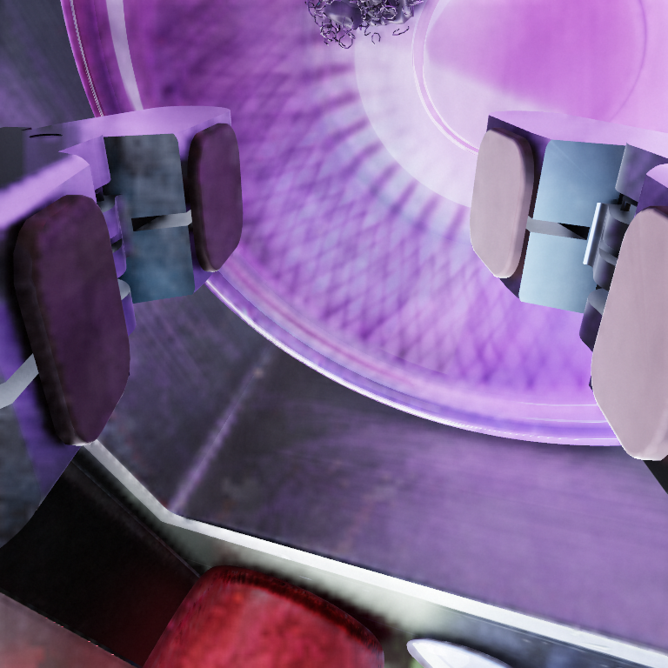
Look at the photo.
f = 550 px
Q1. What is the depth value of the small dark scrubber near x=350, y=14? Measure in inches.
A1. Looks like 10.4 inches.

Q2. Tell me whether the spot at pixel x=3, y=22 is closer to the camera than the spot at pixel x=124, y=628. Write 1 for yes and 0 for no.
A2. 1

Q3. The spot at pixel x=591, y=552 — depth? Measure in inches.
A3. The camera is 11.1 inches from the spot at pixel x=591, y=552.

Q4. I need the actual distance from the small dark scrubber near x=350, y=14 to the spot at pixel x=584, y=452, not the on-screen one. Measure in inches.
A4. Approximately 10.4 inches.

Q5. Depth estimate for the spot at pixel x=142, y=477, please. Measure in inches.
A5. Its depth is about 13.9 inches.

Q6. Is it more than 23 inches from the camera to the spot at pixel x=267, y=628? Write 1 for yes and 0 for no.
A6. 0

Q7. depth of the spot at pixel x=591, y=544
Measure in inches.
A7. I'd say 11.2 inches.

